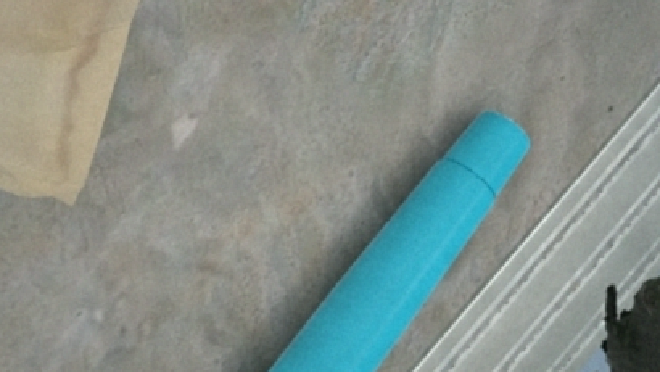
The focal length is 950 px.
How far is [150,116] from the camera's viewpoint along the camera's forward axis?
0.352 metres

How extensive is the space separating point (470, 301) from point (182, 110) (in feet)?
0.587

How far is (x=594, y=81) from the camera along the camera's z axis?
0.457 meters

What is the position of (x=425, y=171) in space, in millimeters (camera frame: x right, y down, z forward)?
(42, -6, 421)

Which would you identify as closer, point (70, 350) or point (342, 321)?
point (70, 350)

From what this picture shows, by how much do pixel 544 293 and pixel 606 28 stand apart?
0.131 metres

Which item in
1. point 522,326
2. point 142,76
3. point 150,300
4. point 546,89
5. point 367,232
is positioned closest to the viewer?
point 142,76

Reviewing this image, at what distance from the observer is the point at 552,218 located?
469 mm

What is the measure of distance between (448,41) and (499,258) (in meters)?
0.109

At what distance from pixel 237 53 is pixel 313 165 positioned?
0.188ft

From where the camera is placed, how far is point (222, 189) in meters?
0.374

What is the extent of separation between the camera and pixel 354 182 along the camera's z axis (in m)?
0.404

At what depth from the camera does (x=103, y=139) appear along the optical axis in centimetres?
34.5

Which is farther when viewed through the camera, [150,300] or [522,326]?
[522,326]

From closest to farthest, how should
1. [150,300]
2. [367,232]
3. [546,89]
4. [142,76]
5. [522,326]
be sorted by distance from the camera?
[142,76] → [150,300] → [367,232] → [546,89] → [522,326]

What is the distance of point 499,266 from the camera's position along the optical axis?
0.462m

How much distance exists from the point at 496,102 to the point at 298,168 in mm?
101

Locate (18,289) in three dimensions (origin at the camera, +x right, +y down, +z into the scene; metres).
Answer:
(-0.114, 0.037, 0.342)

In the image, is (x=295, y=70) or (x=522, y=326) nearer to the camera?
(x=295, y=70)

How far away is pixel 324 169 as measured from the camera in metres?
0.395

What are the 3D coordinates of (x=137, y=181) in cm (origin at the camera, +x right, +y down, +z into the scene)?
(-7.2, -0.2, 35.5)

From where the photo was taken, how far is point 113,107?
0.344m

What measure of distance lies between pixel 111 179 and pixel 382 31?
4.95 inches
